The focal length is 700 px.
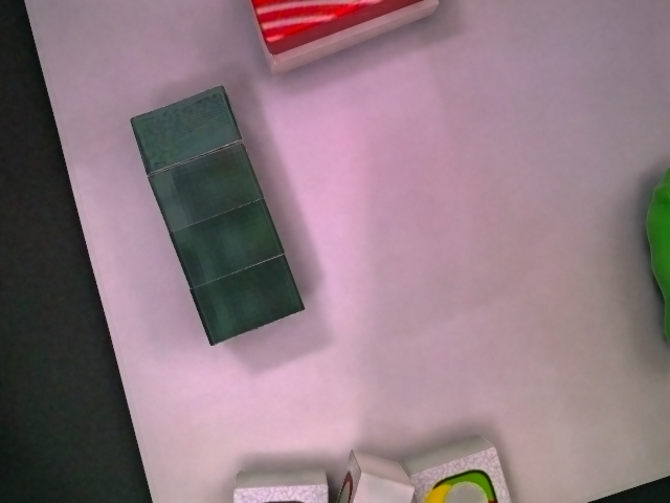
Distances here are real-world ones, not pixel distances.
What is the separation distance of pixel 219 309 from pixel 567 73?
7.13 inches

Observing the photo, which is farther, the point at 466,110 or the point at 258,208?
the point at 466,110

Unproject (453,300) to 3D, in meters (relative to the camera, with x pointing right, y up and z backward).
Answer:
(0.051, -0.021, -0.298)

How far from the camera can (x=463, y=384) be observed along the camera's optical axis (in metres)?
0.30

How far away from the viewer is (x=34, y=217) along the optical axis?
0.29 metres

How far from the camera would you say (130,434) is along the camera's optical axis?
29.4cm

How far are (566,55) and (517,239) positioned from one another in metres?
0.08

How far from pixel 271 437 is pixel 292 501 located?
30 millimetres

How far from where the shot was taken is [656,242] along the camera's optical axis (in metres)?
0.29

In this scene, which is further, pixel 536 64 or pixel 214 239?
pixel 536 64

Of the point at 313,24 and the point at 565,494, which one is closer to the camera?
the point at 313,24

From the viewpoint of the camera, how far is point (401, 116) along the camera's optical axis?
29.8cm

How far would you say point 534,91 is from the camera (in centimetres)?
30.3

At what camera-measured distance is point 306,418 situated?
29.2cm

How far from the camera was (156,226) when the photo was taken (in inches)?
11.40

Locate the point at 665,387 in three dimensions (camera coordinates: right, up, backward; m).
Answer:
(0.144, -0.059, -0.305)

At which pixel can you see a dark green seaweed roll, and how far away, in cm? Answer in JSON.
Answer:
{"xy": [215, 113], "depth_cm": 25.5}

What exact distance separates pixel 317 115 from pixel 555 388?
0.15 meters
